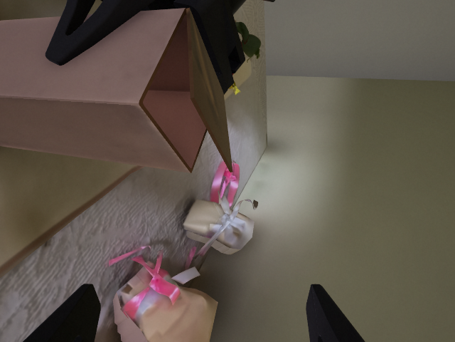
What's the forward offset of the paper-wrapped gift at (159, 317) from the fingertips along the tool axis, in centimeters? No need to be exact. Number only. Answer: 17
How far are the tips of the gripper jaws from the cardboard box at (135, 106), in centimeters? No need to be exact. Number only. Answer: 8
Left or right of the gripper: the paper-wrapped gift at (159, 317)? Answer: left
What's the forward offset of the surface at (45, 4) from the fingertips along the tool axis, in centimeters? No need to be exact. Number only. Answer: 27
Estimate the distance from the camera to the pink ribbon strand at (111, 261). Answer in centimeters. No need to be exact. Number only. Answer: 43
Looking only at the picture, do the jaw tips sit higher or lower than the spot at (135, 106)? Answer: lower
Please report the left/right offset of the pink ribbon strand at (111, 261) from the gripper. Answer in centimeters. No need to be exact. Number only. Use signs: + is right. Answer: -15
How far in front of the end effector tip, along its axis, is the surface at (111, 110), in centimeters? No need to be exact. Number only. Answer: 7
